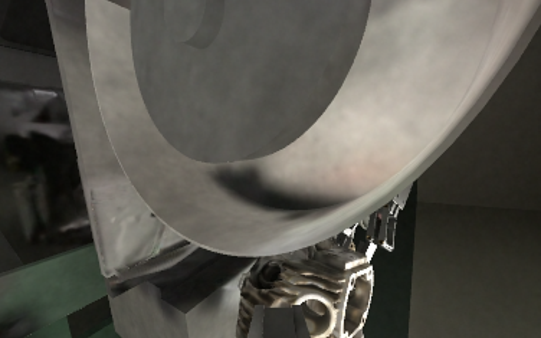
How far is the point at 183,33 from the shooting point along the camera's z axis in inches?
3.58

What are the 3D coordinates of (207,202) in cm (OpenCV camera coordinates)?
(-4.4, 2.4, 15.0)

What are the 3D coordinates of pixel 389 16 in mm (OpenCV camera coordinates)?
(56, -72, 106)

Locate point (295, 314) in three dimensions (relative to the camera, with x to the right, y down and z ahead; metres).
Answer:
(0.011, 0.066, 0.095)

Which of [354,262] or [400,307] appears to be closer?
[354,262]

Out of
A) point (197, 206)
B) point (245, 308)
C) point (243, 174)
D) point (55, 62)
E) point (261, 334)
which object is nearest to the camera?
point (261, 334)

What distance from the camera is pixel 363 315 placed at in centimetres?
22.5

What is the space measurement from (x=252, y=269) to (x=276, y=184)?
0.127 m

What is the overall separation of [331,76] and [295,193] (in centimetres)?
8.5

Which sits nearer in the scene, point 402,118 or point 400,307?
point 402,118

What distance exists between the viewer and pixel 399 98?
0.350ft

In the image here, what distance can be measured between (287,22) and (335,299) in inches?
7.94

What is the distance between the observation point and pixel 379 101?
112 mm

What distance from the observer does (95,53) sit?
14.9cm

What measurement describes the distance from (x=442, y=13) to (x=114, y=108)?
0.195 metres

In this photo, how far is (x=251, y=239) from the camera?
4.00 inches

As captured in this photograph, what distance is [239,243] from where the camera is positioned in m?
0.098

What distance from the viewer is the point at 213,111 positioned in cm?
9.9

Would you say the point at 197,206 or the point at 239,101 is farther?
the point at 197,206

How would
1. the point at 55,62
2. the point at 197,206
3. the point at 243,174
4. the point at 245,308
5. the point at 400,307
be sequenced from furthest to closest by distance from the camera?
the point at 400,307 → the point at 55,62 → the point at 245,308 → the point at 243,174 → the point at 197,206

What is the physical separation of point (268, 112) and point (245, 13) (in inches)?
1.50

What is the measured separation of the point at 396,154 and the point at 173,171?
14.7 cm

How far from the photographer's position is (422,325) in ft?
3.584
